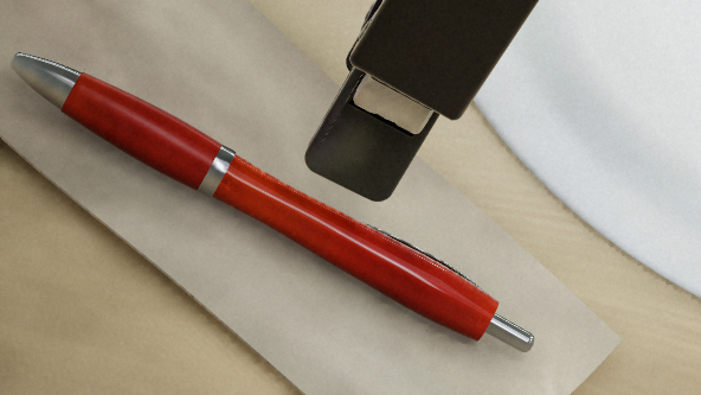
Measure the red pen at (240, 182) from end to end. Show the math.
Physical size: about 13.8 cm
Endpoints: (13, 58), (534, 344)
Size in the image = sqrt((534 - 13)^2 + (344 - 58)^2) = 594 px
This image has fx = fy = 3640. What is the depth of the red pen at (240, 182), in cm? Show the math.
Distance from the camera = focal length * physical size / size in the image = 3640 * 13.8 / 594 = 84.6 cm
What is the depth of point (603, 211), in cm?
92.3
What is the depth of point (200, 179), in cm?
84.2
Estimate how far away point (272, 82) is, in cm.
89.2
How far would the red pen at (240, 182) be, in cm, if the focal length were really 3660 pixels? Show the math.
Distance from the camera = focal length * physical size / size in the image = 3660 * 13.8 / 594 = 85.0 cm
